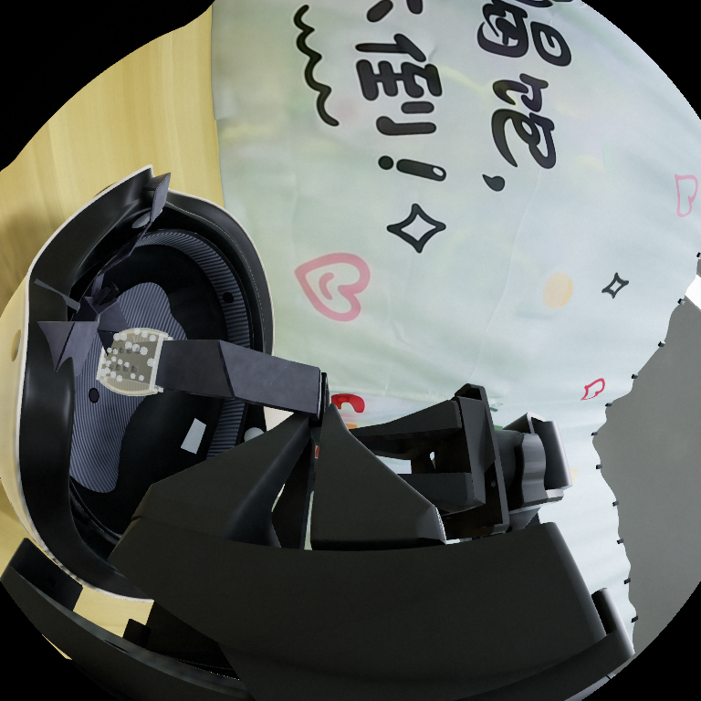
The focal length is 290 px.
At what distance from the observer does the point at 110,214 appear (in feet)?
0.26

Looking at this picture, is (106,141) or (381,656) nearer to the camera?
(381,656)

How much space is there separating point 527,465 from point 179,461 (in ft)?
0.85

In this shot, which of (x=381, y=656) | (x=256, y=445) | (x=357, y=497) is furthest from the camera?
(x=256, y=445)

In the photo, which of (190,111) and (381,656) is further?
(190,111)

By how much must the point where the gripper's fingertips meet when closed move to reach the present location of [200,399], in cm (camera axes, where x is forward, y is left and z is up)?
(12.3, 12.5, -1.8)

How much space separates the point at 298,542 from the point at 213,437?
17.7 cm

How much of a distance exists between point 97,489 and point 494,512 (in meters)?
0.25

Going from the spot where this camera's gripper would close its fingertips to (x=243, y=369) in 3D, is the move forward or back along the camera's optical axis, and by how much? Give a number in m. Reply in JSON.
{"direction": "back", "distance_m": 0.028}

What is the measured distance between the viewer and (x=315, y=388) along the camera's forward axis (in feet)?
0.31

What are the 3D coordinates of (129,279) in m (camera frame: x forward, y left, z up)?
(0.167, 0.165, 0.053)

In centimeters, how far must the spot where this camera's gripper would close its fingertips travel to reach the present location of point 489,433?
11.3

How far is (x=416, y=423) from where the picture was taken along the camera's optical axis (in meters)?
0.16

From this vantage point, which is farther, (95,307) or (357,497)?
(95,307)

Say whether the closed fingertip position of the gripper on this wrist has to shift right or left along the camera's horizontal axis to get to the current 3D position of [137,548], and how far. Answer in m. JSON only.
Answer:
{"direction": "left", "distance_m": 0.020}

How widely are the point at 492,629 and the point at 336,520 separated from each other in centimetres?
2.6

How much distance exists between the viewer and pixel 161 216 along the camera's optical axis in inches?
4.78

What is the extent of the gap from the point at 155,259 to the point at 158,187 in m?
0.10

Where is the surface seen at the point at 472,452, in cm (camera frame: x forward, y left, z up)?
(15.1, -7.1, -5.9)

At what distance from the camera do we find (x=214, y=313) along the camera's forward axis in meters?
0.24

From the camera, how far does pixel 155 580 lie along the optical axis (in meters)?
0.02

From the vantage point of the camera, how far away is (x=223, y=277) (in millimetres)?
212

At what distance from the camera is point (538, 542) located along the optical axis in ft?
0.09

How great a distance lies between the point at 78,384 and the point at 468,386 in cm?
27.2

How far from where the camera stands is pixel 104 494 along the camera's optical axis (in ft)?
0.41

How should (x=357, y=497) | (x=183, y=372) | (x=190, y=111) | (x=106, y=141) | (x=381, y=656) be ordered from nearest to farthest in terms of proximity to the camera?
(x=381, y=656), (x=357, y=497), (x=183, y=372), (x=106, y=141), (x=190, y=111)

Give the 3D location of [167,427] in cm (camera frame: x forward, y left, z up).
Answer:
(21.0, 15.8, -6.7)
